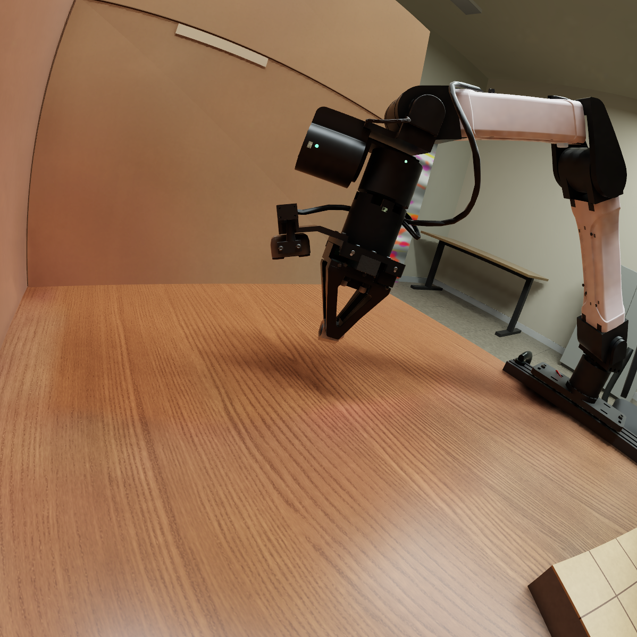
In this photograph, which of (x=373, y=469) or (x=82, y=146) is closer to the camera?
(x=373, y=469)

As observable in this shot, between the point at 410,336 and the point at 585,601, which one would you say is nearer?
the point at 585,601

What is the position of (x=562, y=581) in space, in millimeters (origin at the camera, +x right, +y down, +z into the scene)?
(178, 194, 155)

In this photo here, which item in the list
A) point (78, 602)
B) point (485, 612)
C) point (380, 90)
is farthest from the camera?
point (380, 90)

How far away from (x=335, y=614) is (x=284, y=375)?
284 mm

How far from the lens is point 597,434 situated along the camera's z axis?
0.416 m

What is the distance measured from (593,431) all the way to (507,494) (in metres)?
0.294

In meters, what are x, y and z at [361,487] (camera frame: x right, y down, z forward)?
(0.037, 0.147, 0.274)

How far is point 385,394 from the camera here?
16.75 inches

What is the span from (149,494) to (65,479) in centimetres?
6.9

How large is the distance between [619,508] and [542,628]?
236 mm

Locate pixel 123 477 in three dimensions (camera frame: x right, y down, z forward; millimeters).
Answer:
(-149, 122, 217)

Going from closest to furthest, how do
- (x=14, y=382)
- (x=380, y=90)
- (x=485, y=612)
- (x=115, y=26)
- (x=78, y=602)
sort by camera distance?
(x=78, y=602)
(x=485, y=612)
(x=14, y=382)
(x=115, y=26)
(x=380, y=90)

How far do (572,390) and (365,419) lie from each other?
1.231 ft

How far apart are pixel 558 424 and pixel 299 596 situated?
0.472 m

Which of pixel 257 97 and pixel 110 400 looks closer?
pixel 110 400

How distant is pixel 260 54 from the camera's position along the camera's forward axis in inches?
18.89

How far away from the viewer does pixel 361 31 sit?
1.825ft

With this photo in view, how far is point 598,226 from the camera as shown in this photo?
330 millimetres

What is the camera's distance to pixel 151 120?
0.442m

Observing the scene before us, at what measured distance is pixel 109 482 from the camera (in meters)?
0.208

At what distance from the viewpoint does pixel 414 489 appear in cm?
28.1

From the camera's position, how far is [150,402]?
0.999 feet
